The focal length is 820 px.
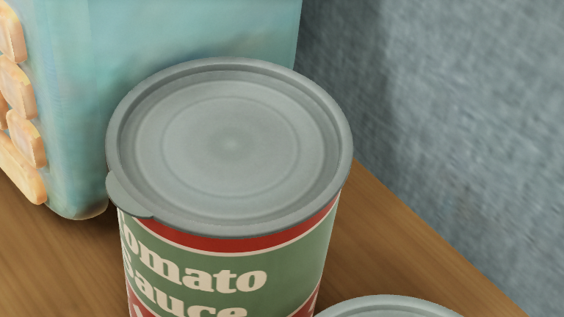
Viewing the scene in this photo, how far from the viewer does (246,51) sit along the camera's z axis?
0.879ft

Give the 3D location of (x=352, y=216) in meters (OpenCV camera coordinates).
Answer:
(0.026, 0.022, 0.302)

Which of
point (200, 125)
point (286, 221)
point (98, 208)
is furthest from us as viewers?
point (98, 208)

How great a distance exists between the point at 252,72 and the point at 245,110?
0.050 feet

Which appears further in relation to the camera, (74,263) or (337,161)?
(74,263)

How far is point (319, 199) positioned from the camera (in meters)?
0.203

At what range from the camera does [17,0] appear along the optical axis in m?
0.209

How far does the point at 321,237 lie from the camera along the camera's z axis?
0.718 ft

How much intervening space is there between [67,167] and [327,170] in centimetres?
8.3

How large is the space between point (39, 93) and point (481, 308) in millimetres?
161

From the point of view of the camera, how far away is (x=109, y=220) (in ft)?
0.958

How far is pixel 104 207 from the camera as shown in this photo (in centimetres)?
26.6

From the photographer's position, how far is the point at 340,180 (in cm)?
20.8

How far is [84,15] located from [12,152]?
0.085 m

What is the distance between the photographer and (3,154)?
27.9 cm

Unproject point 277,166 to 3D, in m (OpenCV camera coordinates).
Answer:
(-0.001, 0.002, 0.213)

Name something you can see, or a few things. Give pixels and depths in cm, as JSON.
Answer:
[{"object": "tomato sauce can", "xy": [248, 194], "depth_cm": 20.6}]
